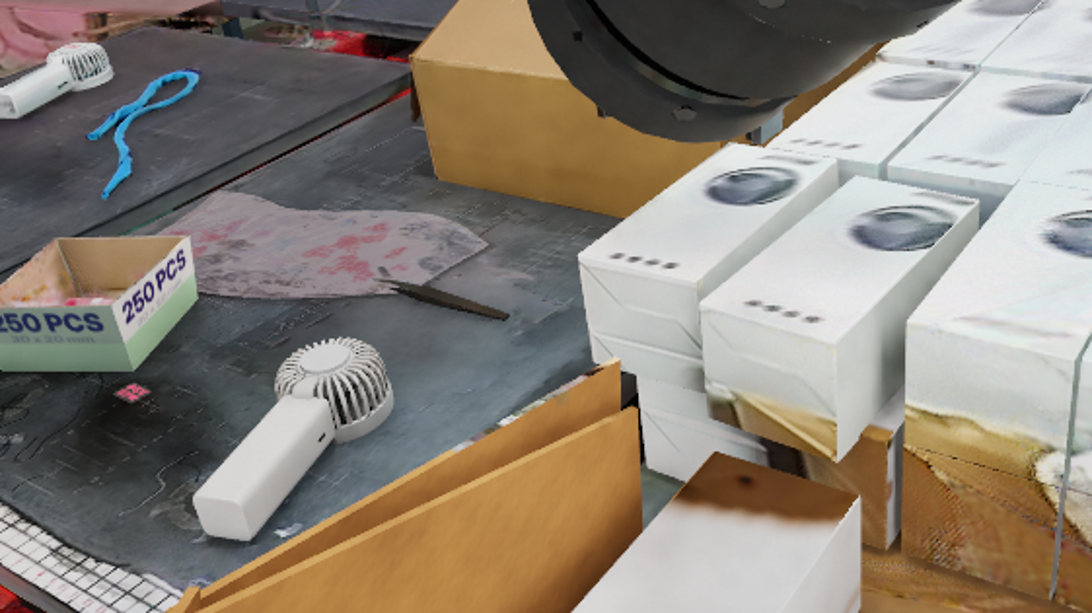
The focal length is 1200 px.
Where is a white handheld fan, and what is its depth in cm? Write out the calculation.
Pixel: (308, 409)
Endpoints: (196, 513), (377, 352)
Apparent size = sqrt((377 - 196)^2 + (513 - 352)^2) = 242 px
Actual size ≈ 13.0 cm
Depth = focal length * actual size / apparent size = 1200 * 13.0 / 242 = 64.5 cm
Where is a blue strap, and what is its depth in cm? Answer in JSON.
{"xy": [123, 170], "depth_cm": 102.1}
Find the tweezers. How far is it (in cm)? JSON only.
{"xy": [454, 302], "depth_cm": 75.9}
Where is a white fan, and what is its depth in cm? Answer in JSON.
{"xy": [71, 76], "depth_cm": 123.2}
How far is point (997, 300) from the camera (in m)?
0.482
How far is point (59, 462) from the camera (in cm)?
66.0
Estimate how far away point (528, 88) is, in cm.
84.1
